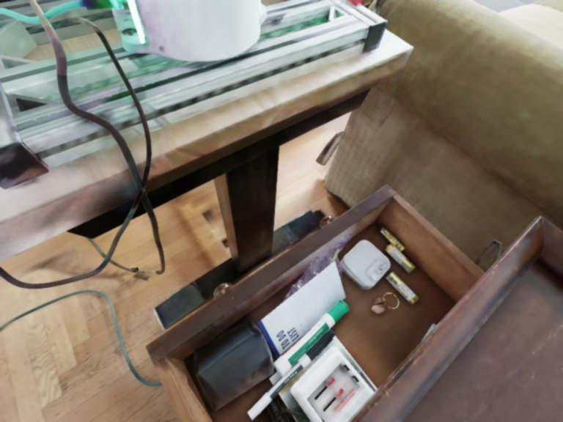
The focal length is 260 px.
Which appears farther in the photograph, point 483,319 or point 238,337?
point 238,337

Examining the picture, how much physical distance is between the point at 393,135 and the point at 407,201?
0.208 meters

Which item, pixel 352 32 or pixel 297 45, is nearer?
pixel 297 45

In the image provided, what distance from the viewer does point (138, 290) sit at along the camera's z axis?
0.888m

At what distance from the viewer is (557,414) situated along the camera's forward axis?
0.774 ft

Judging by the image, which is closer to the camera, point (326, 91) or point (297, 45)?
point (297, 45)

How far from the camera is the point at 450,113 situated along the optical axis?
535 mm

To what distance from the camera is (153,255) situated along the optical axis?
37.54 inches

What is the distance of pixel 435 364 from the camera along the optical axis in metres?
0.230

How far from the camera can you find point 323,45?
0.353 meters

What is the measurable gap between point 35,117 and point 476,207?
0.809 m

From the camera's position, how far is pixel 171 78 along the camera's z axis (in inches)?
11.25

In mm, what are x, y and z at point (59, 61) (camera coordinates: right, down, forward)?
(-195, -131, 232)

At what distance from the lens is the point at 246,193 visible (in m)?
0.478

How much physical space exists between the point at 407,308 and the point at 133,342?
809 mm

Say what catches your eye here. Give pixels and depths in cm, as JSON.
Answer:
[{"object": "white charger", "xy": [367, 267], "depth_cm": 38.9}, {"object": "green marker", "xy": [300, 349], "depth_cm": 32.3}, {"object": "battery", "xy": [402, 290], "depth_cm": 38.1}, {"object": "black box", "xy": [234, 368], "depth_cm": 29.6}, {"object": "slim marker", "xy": [254, 409], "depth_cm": 28.8}, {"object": "white to-do list sheet", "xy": [284, 331], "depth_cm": 33.3}]

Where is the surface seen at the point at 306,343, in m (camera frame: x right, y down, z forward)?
(0.030, 0.164, 0.327)

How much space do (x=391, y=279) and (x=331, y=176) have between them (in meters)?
0.686
